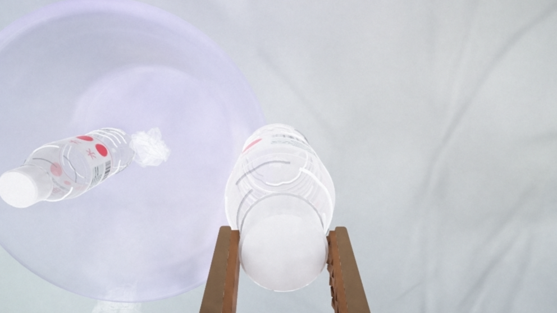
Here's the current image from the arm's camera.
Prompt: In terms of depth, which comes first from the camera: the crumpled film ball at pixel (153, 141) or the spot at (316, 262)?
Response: spot at (316, 262)

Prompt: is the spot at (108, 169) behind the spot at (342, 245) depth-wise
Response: Yes

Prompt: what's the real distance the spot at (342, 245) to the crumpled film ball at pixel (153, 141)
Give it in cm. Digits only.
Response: 33.9

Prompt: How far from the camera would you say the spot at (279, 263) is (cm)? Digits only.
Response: 11.7

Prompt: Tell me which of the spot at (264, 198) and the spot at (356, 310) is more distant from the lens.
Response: spot at (264, 198)

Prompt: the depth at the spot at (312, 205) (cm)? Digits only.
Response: 13.1

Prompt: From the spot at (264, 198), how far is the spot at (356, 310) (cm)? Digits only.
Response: 5.3

